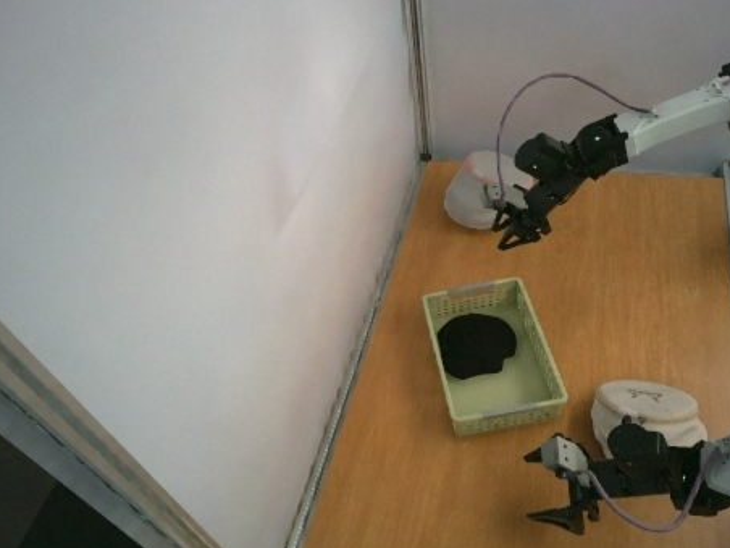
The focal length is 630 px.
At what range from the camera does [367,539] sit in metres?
1.07

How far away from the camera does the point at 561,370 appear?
1.23 m

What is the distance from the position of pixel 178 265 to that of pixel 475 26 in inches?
40.86

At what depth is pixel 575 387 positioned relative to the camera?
1199 mm

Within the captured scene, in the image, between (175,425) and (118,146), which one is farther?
(175,425)

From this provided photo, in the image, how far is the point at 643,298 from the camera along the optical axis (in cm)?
131.0

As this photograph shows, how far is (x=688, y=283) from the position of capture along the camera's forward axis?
1318mm

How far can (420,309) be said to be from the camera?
1.37 metres

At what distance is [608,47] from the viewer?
1398mm

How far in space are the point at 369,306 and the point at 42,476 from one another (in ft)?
4.40

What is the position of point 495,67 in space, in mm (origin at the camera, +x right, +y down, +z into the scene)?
(308, -491, 1502)

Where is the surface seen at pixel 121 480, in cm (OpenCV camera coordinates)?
(-22.3, 19.0, 56.4)

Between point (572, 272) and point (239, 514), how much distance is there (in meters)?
0.87

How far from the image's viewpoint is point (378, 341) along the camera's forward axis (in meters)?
1.33

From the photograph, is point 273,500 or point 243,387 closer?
point 243,387

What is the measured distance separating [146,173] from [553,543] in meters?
0.85

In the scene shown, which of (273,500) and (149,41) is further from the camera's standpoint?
(273,500)
